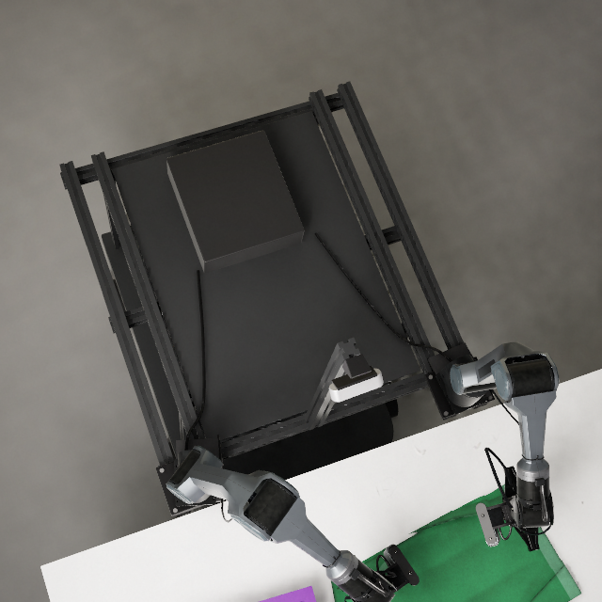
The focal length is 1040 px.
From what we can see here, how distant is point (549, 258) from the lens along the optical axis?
3169 mm

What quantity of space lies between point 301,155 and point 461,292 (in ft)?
2.974

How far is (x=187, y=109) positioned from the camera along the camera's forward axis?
3.218 metres

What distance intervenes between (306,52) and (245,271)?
1269 mm

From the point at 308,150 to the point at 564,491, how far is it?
94.4 centimetres

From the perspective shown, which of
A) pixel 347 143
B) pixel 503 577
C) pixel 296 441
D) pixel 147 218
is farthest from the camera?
pixel 347 143

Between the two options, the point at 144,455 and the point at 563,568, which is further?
the point at 144,455

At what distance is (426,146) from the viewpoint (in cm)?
325.4

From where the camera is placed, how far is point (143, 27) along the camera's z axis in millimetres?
3297

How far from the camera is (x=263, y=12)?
3.357 m

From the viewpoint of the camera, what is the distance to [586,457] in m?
2.198

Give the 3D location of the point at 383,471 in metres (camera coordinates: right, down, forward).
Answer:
(0.170, 0.352, 2.148)

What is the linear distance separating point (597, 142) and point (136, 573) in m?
2.077

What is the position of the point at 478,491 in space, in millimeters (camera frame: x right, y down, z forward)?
(367, 394, 2153)

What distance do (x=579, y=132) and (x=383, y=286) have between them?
133.2 cm

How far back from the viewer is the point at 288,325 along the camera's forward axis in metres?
2.262

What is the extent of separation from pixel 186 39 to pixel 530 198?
3.901ft

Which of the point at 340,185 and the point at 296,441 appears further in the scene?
the point at 296,441

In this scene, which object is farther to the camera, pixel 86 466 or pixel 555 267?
pixel 555 267

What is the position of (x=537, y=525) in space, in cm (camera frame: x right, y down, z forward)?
(42.1, 40.0, 185.5)

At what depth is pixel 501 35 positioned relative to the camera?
11.199ft

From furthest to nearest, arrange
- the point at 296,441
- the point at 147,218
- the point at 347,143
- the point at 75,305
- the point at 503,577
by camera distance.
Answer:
the point at 347,143
the point at 75,305
the point at 296,441
the point at 147,218
the point at 503,577

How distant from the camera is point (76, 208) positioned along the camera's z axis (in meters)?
2.279
